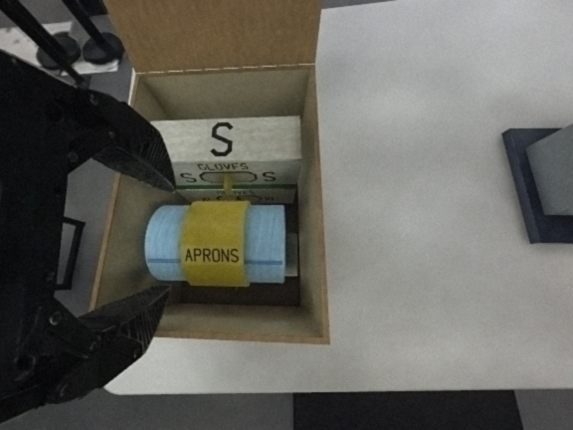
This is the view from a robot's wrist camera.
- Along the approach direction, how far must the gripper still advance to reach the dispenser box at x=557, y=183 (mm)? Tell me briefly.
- 105 millimetres in the pointing direction.
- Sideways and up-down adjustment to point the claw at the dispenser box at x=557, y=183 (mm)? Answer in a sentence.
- Move 417 millimetres to the right and 64 millimetres up to align with the dispenser box at x=557, y=183.
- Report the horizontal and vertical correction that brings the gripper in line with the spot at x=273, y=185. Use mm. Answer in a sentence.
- The move is 83 millimetres to the right and 57 millimetres up.
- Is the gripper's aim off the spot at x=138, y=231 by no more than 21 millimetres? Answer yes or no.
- No.
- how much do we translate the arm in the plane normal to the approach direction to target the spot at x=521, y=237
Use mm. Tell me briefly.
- Just 397 millimetres to the right and 1 millimetre up.
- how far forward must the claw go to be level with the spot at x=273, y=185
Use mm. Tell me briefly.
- Looks like 52 millimetres.
